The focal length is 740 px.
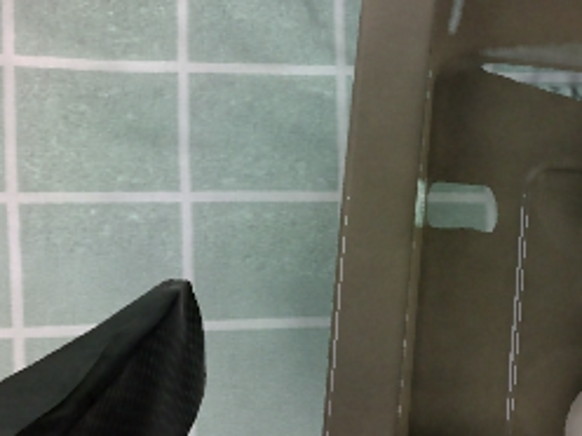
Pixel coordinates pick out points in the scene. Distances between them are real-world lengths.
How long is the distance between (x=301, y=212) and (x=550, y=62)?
0.306 feet

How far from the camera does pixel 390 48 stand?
0.141 metres

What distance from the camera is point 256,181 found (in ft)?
0.759

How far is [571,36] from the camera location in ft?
0.678

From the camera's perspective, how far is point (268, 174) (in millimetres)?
231

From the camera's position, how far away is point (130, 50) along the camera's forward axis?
22.9 cm

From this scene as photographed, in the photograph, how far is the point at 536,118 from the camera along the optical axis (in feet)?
0.758

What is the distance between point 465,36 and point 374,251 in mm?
98

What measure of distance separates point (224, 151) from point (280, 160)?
17 millimetres

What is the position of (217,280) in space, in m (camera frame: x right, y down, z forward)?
(-0.022, 0.019, 0.233)

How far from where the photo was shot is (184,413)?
0.117 metres

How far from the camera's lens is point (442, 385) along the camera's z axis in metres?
0.233

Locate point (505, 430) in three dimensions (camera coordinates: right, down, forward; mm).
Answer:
(70, 70, 234)

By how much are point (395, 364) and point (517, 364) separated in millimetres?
105

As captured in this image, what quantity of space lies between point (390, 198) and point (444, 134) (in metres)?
0.096

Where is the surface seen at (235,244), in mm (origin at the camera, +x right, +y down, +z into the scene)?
(-16, 8, 232)

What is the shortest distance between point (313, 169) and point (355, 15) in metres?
0.050

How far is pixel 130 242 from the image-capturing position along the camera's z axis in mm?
232
